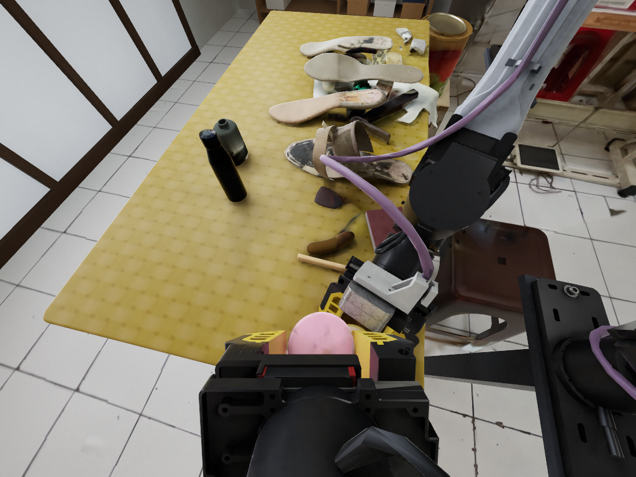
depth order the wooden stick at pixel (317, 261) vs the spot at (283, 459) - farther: The wooden stick at pixel (317, 261)
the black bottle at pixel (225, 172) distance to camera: 13.5 in
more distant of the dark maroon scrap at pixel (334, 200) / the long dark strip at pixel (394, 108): The long dark strip
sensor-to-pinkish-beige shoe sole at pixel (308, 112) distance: 18.7 in
